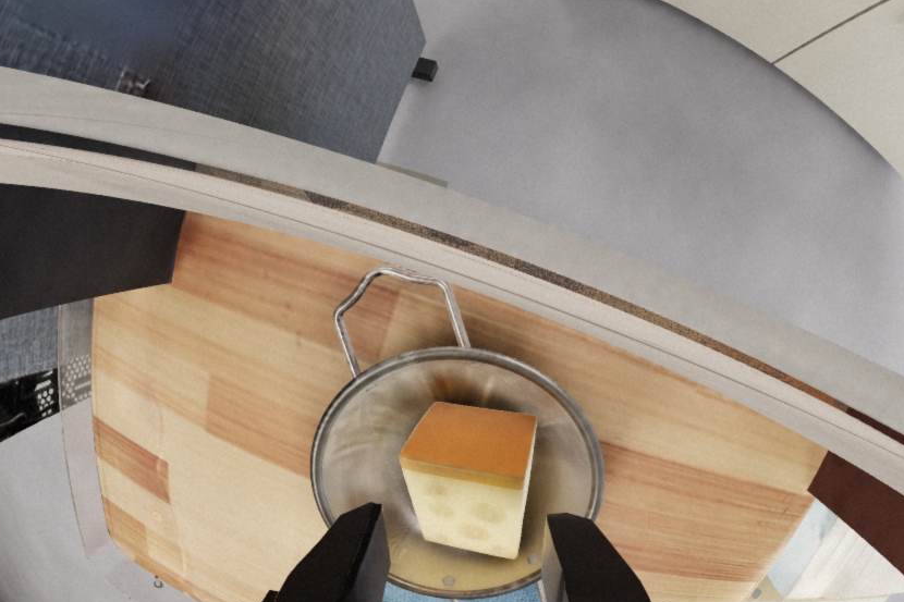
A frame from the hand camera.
Tool tip moves 80 mm along its heading. Still short of the spot at [564, 478] afterwards? Answer yes or no. No.
Distance and direction, both horizontal and vertical, from the gripper's aim to the cheese wedge? 6 mm to the right, 10 mm up.
My hand camera: how far up or down to the spot at [405, 271] from my aim? 71 mm up.
The gripper needs to line up with the spot at [472, 470]; what side-to-side move does that take? 1 mm to the right.
How far is the spot at [472, 470] displaced vertically from the end effector's aim, in the end effector frame? 18 mm up.
Robot self-check: advance 30 mm in gripper direction; still short of the cheese wedge? Answer yes or no. No.
Which direction, left or right, aligns the end effector with the spot at [564, 478]? Right.
